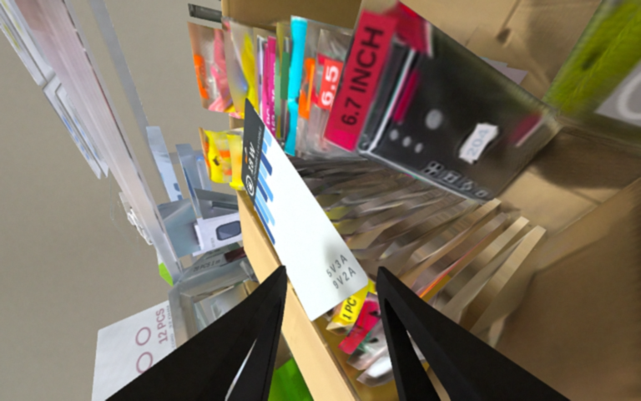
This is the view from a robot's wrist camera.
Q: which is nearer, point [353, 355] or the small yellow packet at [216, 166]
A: Pretty sure it's point [353, 355].
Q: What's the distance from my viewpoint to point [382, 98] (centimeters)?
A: 13.4 cm or so.
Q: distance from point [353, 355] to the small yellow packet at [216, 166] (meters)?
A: Roughly 0.261 m.
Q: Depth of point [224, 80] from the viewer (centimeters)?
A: 20.5 cm from the camera.
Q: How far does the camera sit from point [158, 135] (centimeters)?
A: It's 44.0 cm away.
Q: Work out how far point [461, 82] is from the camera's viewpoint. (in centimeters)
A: 13.0 cm or so.
